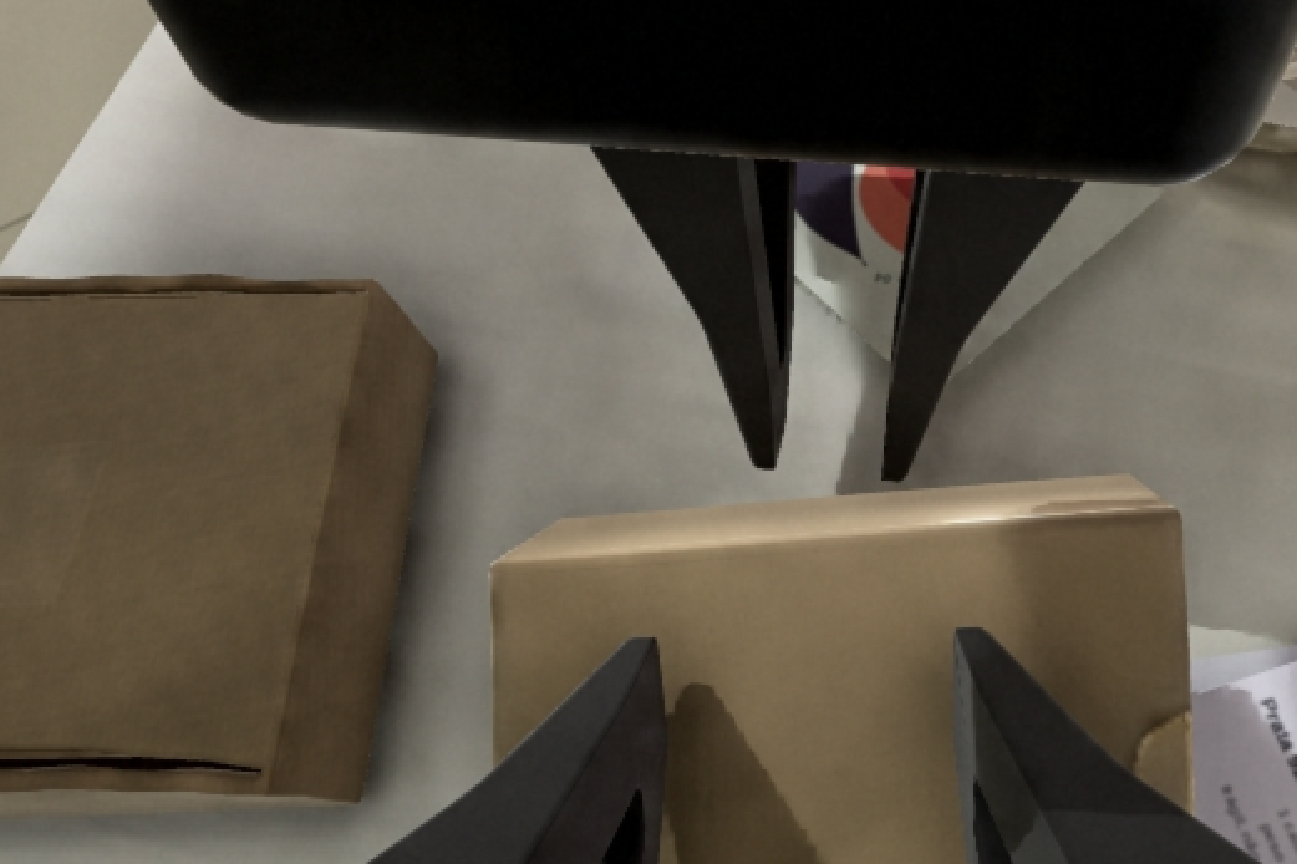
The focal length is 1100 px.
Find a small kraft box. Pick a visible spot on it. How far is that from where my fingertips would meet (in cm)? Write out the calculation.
Where the fingertips would meet: pixel (807, 680), depth: about 11.5 cm
Small kraft box: pixel (3, 653), depth: about 15.0 cm
Forward = object depth - fingertip depth = 15.0 - 11.5 = 3.5 cm
Right of the fingertips: about -11.0 cm
Down from the fingertips: about 0.9 cm
Total distance = sqrt(forward^2 + right^2 + down^2) = sqrt(3.5^2 + (-11.0)^2 + 0.9^2) = 11.6 cm
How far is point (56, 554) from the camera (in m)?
0.157
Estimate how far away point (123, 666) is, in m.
0.149
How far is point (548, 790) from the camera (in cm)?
7.7
